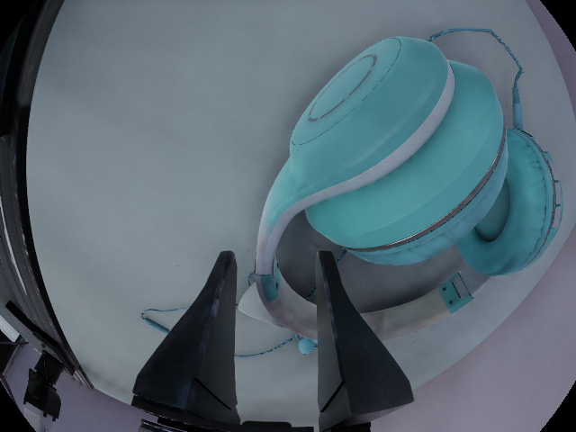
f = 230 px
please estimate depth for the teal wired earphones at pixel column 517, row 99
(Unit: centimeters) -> 6.9 cm
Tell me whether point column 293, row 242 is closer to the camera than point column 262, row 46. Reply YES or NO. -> NO
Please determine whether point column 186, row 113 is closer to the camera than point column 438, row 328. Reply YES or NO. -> YES
